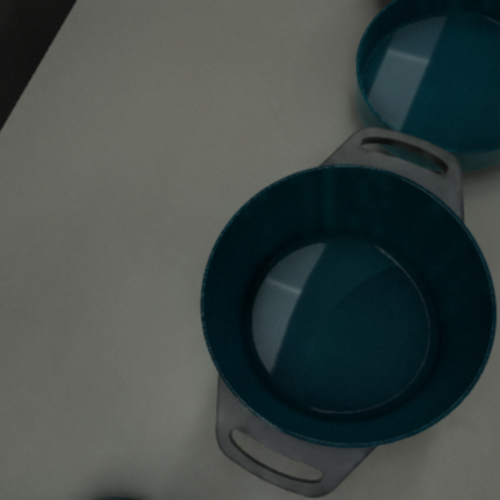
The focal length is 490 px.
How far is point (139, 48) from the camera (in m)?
0.34
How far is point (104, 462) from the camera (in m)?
0.27
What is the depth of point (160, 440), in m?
0.27
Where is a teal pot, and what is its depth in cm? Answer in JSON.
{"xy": [379, 317], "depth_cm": 26.6}
